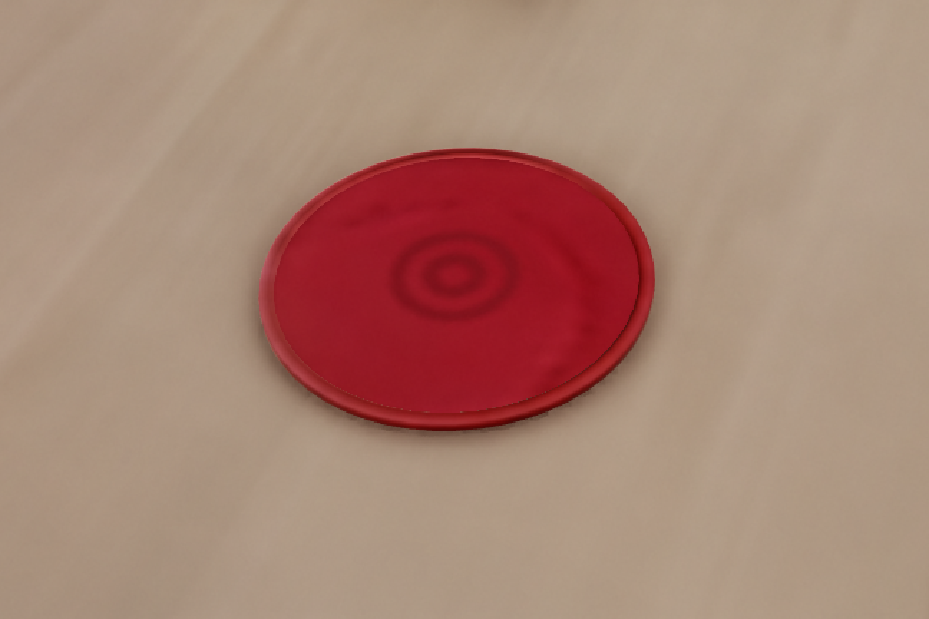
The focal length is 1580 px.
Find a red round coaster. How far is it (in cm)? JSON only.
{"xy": [501, 260], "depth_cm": 36.6}
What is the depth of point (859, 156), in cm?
38.4
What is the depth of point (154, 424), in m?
0.344
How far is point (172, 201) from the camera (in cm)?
39.7
